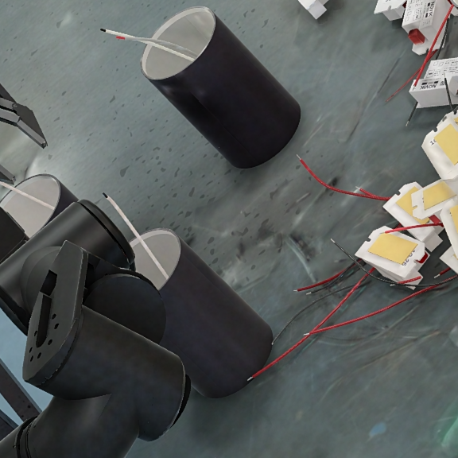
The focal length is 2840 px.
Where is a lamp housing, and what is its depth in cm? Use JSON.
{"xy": [182, 64], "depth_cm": 323.4}
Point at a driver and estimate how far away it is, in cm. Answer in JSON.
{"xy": [426, 25], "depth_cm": 312.9}
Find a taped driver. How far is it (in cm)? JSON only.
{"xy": [378, 278], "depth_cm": 291.7}
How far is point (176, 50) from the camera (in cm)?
322.5
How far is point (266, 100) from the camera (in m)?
3.183
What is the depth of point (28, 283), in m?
2.508
